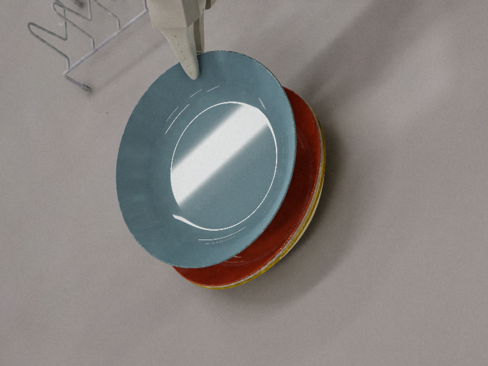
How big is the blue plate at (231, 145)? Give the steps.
Actual span ≈ 20.0 cm
Edges: (171, 265), (241, 53)
Span in the image = sqrt((241 - 171)^2 + (265 - 53)^2) = 223 px
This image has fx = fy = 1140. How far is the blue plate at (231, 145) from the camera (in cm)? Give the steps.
Depth = focal length * actual span / span in the image = 1140 * 20.0 / 223 = 102.2 cm
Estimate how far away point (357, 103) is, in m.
1.053
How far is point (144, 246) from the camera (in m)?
1.035
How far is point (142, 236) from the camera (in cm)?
104.4
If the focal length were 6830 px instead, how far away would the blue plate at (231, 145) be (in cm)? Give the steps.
Depth = focal length * actual span / span in the image = 6830 * 20.0 / 223 = 612.6 cm
